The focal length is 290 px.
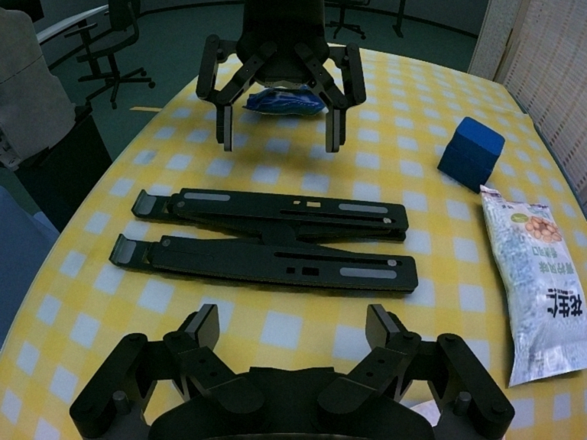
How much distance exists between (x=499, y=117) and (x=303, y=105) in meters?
0.397

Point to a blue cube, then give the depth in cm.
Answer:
(465, 147), 28.4 cm

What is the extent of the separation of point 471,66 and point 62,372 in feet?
4.945

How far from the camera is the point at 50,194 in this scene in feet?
1.296

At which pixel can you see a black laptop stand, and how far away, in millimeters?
[326,270], 219 millimeters

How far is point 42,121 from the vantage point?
0.323m

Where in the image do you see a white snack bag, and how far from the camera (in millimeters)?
(514, 244), 222 millimeters

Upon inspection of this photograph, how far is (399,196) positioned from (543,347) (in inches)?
8.41

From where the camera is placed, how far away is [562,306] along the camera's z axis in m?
0.174

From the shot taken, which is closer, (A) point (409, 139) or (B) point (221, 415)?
(B) point (221, 415)

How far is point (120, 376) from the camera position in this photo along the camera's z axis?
8.0 cm

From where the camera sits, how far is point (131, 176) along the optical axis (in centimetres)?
31.1

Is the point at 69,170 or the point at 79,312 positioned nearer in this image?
the point at 79,312

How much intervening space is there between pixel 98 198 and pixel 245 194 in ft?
0.608

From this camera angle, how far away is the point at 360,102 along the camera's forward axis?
24.0cm

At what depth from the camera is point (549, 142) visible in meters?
0.445

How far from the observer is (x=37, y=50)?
0.269 m

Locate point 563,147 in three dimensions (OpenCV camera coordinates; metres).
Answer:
(0.552, -0.148, 0.402)

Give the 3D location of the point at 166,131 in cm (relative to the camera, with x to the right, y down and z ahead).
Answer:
(-17.7, -12.3, 36.8)

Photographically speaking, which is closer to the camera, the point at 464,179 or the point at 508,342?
the point at 508,342
